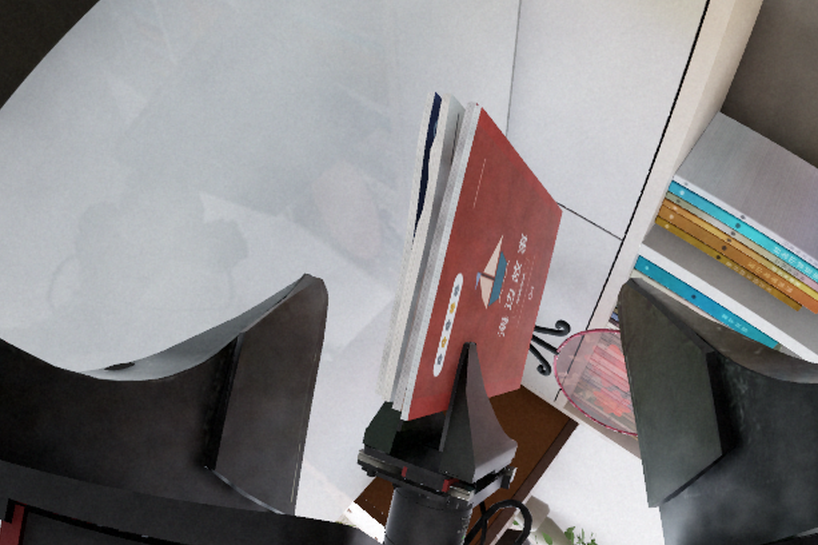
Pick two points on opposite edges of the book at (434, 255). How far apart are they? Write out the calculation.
Real size: about 16.5 cm
Endpoints: (396, 409), (473, 101)
Size in the image = sqrt((473 - 396)^2 + (409 - 101)^2) = 317 px
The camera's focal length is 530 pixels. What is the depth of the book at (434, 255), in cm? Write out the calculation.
Depth = focal length * real size / size in the image = 530 * 16.5 / 317 = 27.6 cm
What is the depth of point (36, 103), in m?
0.168
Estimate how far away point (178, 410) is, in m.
0.075
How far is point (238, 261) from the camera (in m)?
0.343
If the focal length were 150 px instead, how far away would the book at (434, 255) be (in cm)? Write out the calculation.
Depth = focal length * real size / size in the image = 150 * 16.5 / 317 = 7.8 cm
